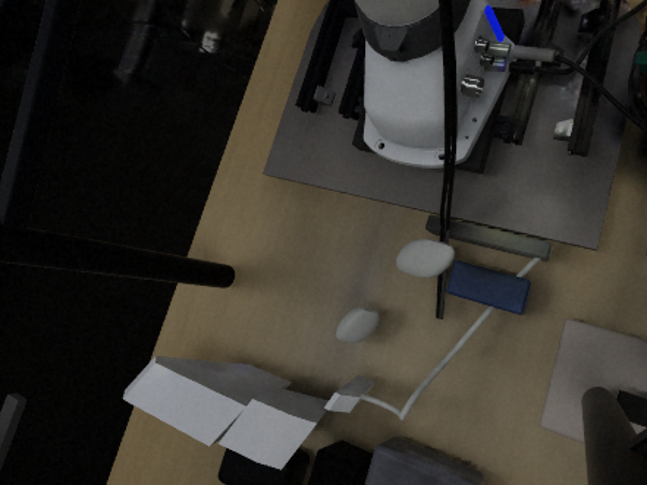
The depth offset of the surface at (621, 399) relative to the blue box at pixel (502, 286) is -8.2 centimetres.
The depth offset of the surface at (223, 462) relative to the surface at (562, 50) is 9.3 centimetres.
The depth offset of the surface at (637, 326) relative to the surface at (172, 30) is -167.4 centimetres.
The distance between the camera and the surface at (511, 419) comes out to 53.3 centimetres.
